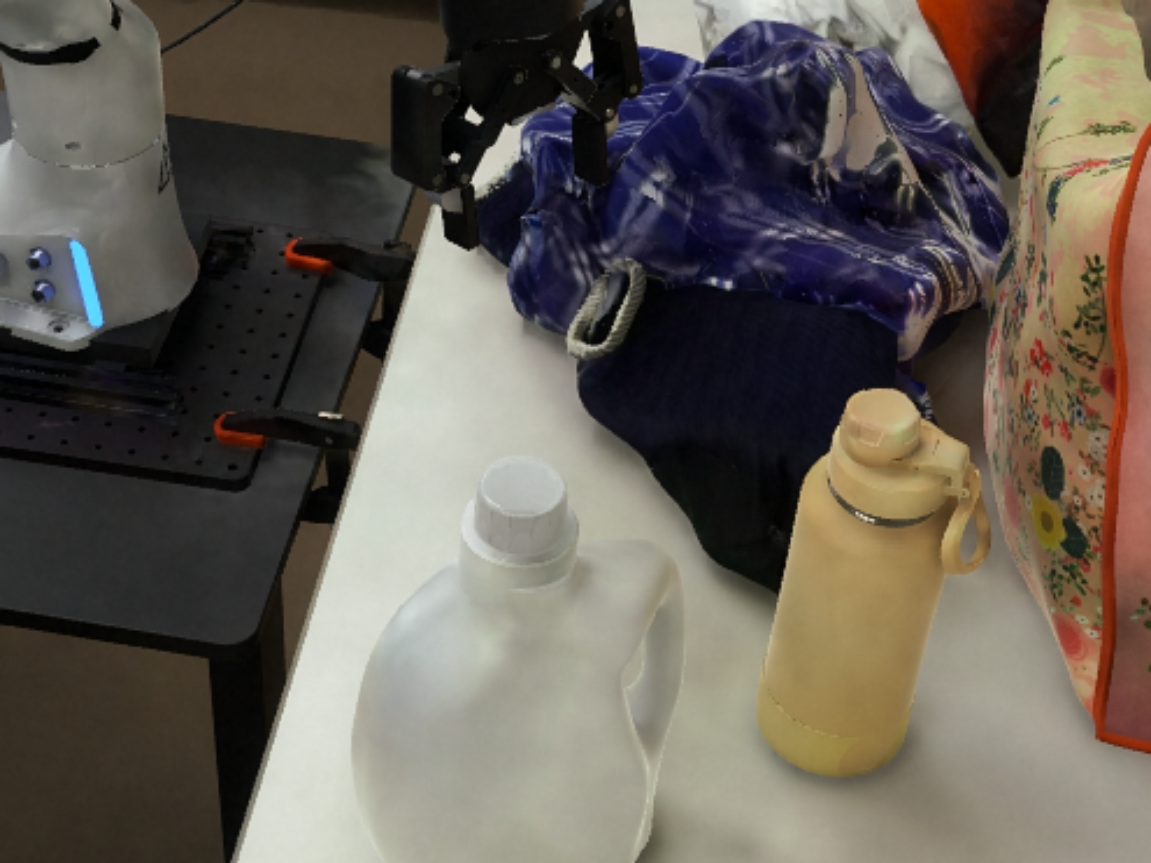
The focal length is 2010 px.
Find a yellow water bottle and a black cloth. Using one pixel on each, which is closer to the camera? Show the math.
Yellow water bottle: pixel (901, 547), depth ≈ 109.5 cm
Black cloth: pixel (740, 531), depth ≈ 133.5 cm
Comparison: 109.5 < 133.5
Closer to the camera: yellow water bottle
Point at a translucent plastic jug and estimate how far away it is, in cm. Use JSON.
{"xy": [470, 750], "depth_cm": 99.9}
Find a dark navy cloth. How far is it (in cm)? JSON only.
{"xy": [733, 403], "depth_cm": 135.4}
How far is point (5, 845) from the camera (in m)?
2.245
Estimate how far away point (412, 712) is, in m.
1.000
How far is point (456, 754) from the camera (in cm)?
100.1
